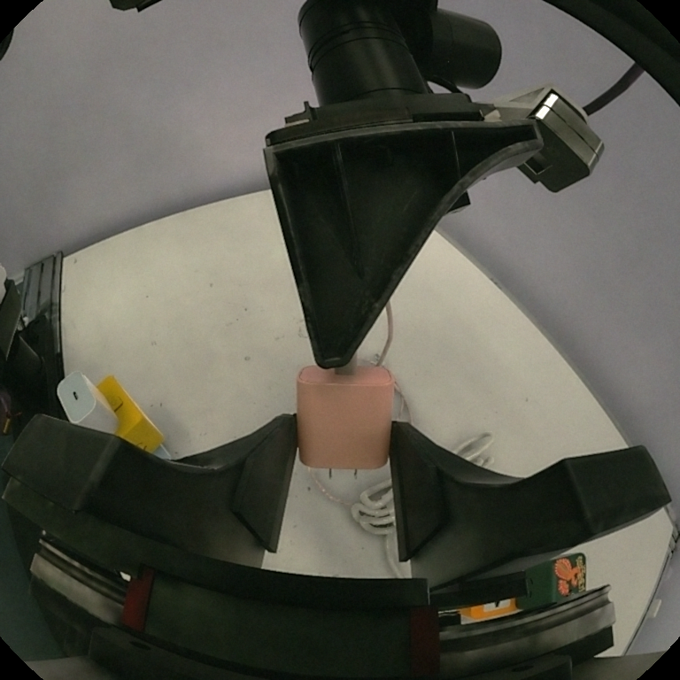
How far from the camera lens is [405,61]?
10.3cm

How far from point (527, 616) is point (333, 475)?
0.982ft

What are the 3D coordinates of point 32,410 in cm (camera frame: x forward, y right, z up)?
(23.1, -36.2, -8.3)

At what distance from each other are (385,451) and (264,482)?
0.061 meters

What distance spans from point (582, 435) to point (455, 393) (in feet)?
0.824

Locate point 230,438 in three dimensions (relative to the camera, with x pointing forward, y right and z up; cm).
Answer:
(30.1, -11.5, -10.4)

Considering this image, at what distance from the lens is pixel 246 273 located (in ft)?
1.450

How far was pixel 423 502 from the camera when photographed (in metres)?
0.085

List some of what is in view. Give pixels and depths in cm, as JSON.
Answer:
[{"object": "white plug charger", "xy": [78, 395], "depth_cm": 16.8}, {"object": "pink plug", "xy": [347, 435], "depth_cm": 12.9}]

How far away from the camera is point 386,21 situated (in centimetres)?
9.9

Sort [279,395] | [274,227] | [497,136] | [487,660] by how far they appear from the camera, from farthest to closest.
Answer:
[274,227]
[279,395]
[497,136]
[487,660]

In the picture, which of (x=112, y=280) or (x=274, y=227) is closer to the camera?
(x=112, y=280)

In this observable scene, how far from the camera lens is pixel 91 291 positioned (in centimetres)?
37.0

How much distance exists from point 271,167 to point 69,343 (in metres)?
0.425

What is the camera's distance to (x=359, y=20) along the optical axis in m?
0.095

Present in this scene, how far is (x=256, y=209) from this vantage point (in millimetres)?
546

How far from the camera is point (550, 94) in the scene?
92 millimetres

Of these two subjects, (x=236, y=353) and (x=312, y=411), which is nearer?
(x=312, y=411)
